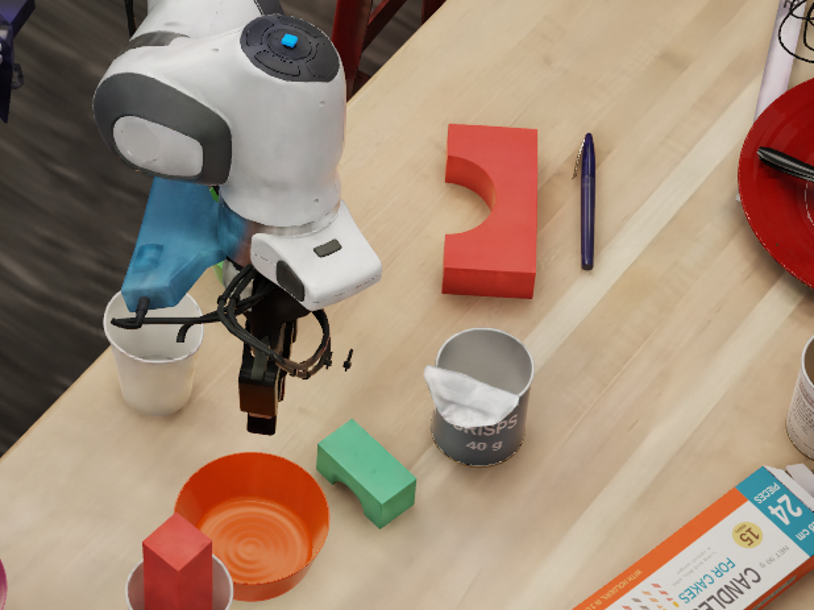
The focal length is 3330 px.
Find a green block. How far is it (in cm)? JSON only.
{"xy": [353, 455], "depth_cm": 258.4}
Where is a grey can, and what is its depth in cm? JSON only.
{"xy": [477, 362], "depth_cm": 263.3}
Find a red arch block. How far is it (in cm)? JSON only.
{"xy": [501, 253], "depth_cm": 270.3}
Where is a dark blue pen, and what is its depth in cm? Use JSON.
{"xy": [585, 214], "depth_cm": 276.0}
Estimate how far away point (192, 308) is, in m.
2.608
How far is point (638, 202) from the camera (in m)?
2.783
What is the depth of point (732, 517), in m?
2.570
